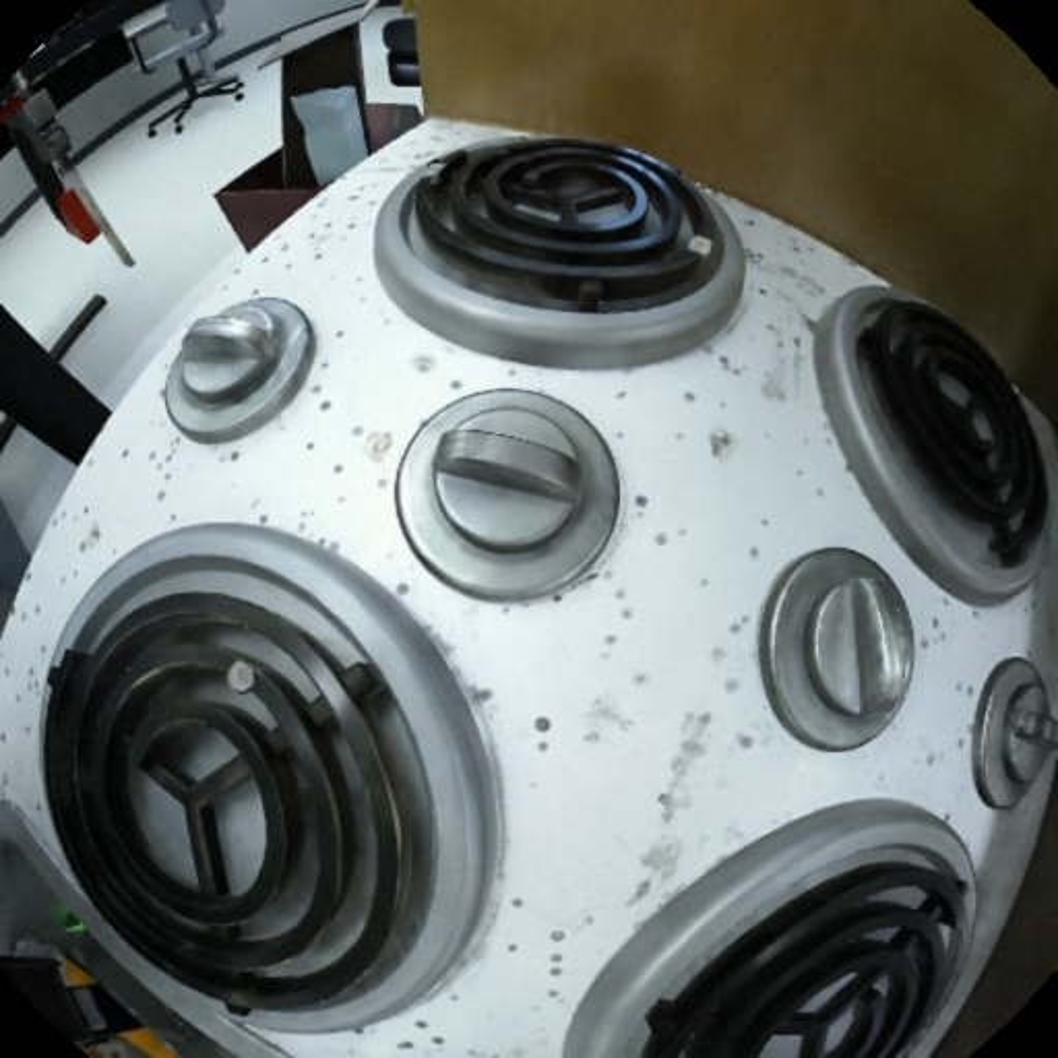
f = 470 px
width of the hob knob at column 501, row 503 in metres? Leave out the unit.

0.032

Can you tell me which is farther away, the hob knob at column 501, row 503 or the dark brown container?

dark brown container

